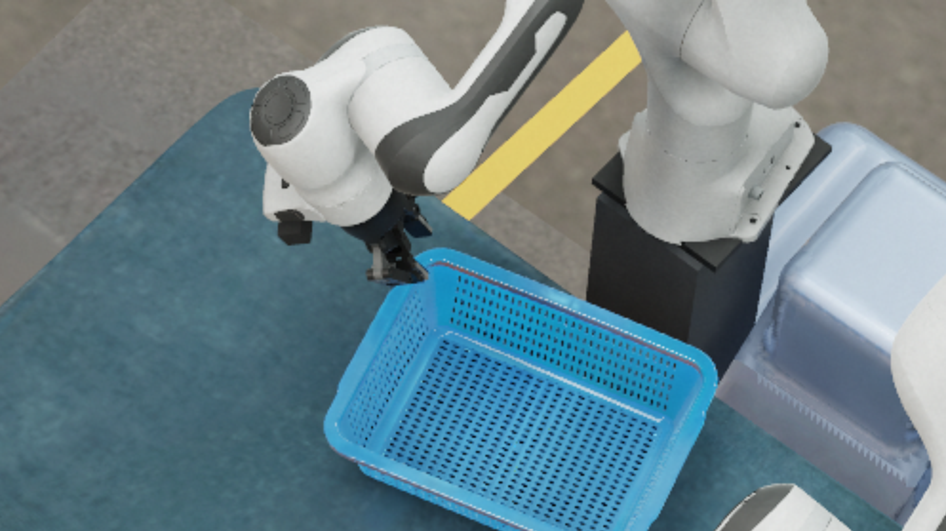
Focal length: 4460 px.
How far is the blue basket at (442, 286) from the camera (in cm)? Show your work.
Actual size ≈ 35.5 cm
Edge pixels: (362, 340), (679, 473)
Apparent size = √((679 − 362)² + (473 − 340)²) = 344 px
Depth = focal length × actual size ÷ apparent size = 4460 × 35.5 ÷ 344 = 460.3 cm
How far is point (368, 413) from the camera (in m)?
4.615
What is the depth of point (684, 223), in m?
4.743
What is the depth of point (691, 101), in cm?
457.6
